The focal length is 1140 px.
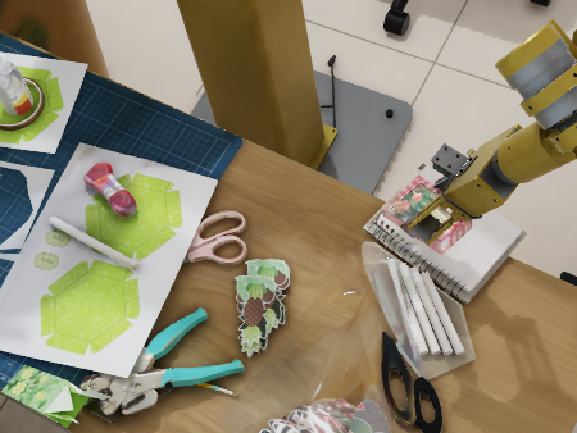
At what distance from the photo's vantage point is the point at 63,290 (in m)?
1.488

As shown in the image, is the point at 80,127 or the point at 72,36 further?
the point at 72,36

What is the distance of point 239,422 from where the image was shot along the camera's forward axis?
54.65 inches

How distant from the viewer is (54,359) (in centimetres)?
143.3

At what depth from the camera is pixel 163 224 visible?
4.973 feet

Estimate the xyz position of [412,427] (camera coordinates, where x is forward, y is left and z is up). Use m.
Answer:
(1.359, -0.147, -0.251)

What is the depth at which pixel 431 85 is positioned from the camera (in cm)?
246.4

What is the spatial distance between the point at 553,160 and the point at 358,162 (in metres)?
1.310

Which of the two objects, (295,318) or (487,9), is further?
(487,9)

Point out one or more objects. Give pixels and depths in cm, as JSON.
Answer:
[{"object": "clear plastic bag", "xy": [400, 287], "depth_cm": 142.7}, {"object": "blue cutting mat", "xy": [142, 131], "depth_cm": 160.4}]

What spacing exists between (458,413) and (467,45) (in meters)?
1.310

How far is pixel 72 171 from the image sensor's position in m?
1.585

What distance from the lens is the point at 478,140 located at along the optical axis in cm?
238.4

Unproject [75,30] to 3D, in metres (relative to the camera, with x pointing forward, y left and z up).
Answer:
(2.259, 0.420, 0.368)

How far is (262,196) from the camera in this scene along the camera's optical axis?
1.534 m

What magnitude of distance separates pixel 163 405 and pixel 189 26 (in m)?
0.778

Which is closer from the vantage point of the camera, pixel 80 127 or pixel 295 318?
pixel 295 318

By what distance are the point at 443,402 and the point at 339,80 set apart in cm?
122.2
